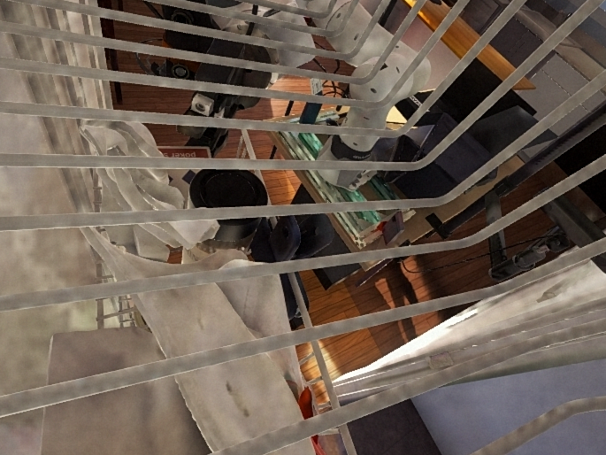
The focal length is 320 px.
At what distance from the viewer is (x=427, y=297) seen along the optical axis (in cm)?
195.2

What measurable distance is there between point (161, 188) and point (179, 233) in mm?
64

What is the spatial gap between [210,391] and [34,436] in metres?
0.07

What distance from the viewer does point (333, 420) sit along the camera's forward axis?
5.0 centimetres

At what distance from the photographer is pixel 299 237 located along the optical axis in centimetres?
18.2

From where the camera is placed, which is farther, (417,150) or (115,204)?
(417,150)

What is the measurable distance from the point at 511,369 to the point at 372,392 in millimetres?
584

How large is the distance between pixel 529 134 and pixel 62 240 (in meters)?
0.22

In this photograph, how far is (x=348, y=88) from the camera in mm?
1176

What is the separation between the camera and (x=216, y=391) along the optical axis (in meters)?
0.10

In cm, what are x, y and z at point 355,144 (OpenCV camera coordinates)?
(14.4, -22.8, 86.2)

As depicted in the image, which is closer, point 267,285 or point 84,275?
point 267,285

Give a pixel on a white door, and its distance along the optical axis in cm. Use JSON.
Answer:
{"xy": [17, 242], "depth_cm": 11.4}

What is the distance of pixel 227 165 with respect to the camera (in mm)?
71

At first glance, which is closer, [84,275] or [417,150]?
[84,275]

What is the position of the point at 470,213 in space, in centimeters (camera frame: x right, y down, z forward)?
(51.6, -4.4, 97.6)

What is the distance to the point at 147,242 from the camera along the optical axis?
228mm

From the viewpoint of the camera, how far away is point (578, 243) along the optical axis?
1.823 ft
